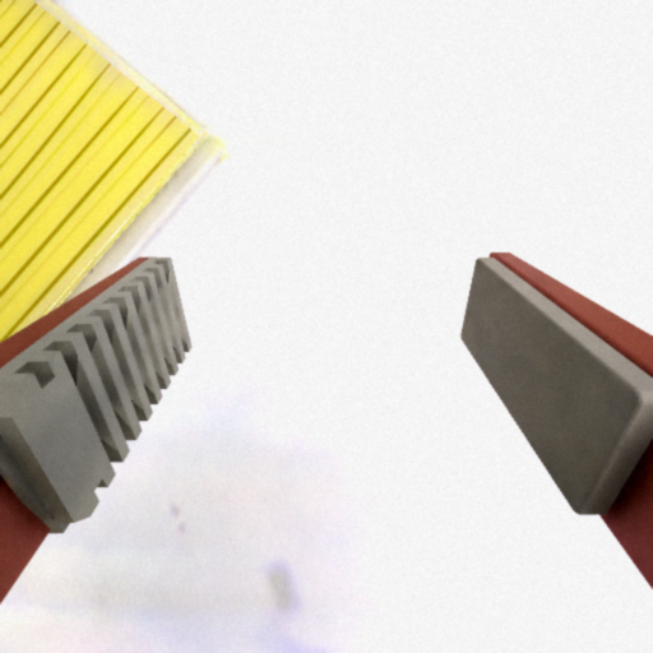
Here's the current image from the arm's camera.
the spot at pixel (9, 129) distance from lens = 26.2 cm
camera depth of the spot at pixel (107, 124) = 25.5 cm
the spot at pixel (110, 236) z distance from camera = 24.8 cm
